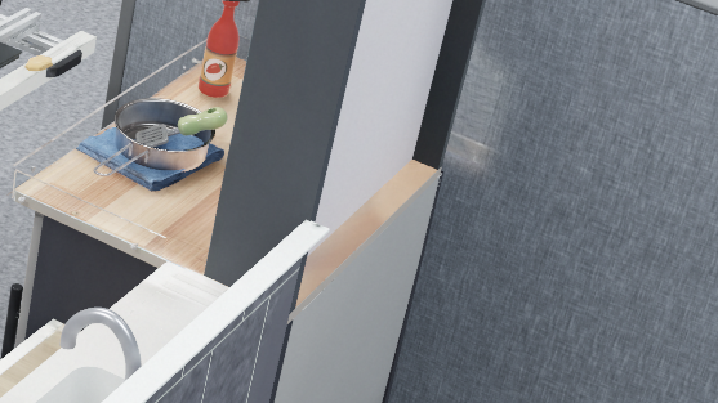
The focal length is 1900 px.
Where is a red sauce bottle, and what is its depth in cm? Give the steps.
Position in the image: (222, 54)
Edges: (206, 46), (236, 51)
Size in pixels = sqrt((236 - 206)^2 + (51 - 46)^2) = 30 px
Actual size: about 3.2 cm
Distance from the camera = focal length * actual size / size in pixels = 1900 * 3.2 / 30 = 202.7 cm
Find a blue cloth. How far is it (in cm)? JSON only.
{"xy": [141, 175], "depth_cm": 179.3}
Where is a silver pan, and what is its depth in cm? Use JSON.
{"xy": [151, 159], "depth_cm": 180.4}
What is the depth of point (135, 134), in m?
1.860
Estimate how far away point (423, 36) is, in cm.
181.9
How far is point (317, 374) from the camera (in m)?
1.814
